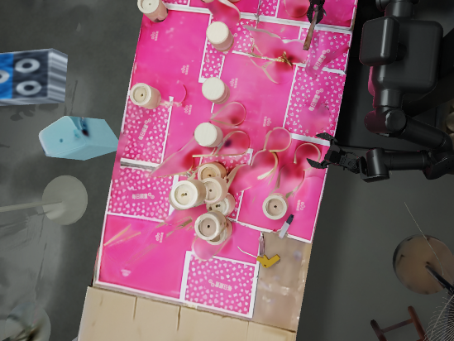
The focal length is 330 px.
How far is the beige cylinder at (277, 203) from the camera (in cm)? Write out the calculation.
Real size ≈ 13.9 cm
Edges: (265, 215), (285, 196)
Size in the image = √((285 - 265)² + (215 - 196)²) = 28 px
Depth = focal length · real size / size in the image = 330 · 13.9 / 28 = 163.8 cm
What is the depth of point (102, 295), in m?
1.876
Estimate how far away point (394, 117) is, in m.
1.137
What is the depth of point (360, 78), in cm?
206.8
